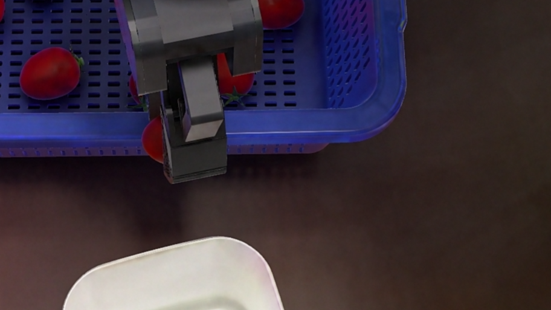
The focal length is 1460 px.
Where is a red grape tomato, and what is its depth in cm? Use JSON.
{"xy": [47, 64], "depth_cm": 86.9}
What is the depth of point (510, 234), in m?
0.884
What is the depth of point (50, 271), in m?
0.853
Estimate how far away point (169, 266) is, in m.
0.785
